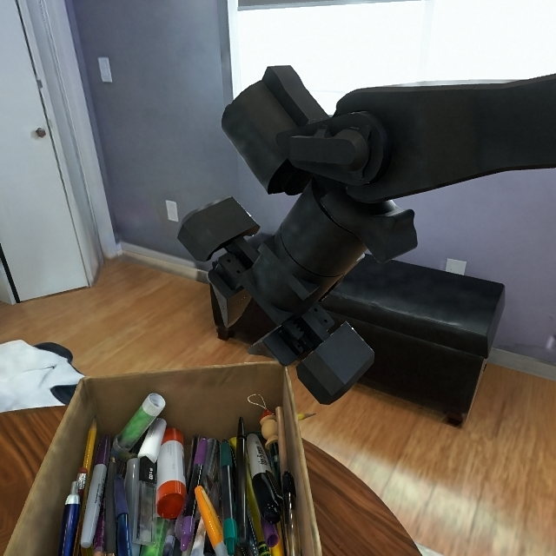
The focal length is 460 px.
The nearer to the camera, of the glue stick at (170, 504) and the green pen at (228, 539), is the green pen.
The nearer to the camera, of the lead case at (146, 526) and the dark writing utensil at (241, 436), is the lead case.
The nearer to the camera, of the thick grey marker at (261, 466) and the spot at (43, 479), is the spot at (43, 479).
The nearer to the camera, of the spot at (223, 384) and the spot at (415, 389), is the spot at (223, 384).
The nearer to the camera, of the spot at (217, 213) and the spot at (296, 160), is the spot at (296, 160).
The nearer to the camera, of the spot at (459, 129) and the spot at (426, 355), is the spot at (459, 129).
